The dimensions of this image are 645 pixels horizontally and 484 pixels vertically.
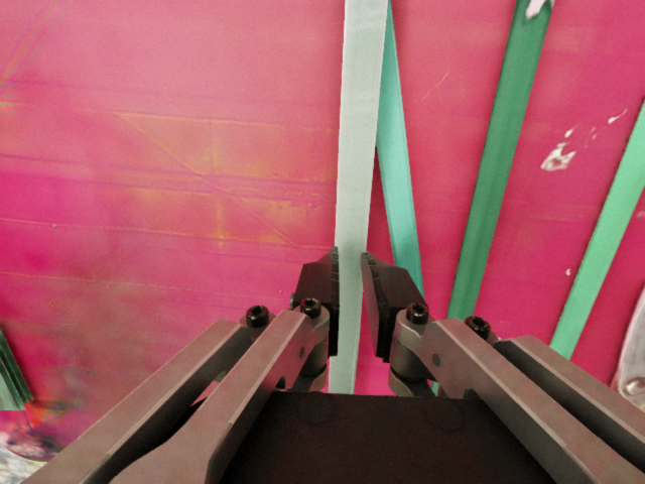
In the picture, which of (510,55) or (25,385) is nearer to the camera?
(510,55)

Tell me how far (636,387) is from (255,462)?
0.273 m

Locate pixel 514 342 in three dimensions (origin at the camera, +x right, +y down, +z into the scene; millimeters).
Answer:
(36, 19, 50)

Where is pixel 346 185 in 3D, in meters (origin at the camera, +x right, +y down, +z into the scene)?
(0.012, -0.029, 0.133)

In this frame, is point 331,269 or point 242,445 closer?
point 242,445

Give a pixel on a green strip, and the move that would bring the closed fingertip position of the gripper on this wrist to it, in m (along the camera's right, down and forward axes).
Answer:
(522, 72), offset (0.084, -0.089, -0.007)

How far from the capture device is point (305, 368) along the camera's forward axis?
0.070 meters

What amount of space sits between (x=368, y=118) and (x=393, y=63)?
3.6 centimetres

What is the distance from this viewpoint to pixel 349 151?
0.128 m

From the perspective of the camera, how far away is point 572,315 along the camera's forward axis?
0.172m

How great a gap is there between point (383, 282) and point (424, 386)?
32 millimetres

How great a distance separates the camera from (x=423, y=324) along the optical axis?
0.213 feet

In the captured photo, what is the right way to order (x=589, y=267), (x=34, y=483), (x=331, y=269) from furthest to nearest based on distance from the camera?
(x=589, y=267), (x=331, y=269), (x=34, y=483)

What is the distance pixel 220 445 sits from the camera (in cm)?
3.2

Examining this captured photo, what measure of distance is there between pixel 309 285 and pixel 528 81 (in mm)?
147

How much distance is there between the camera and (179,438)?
32mm

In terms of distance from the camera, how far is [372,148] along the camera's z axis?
0.124m

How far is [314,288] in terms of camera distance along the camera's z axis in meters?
0.083
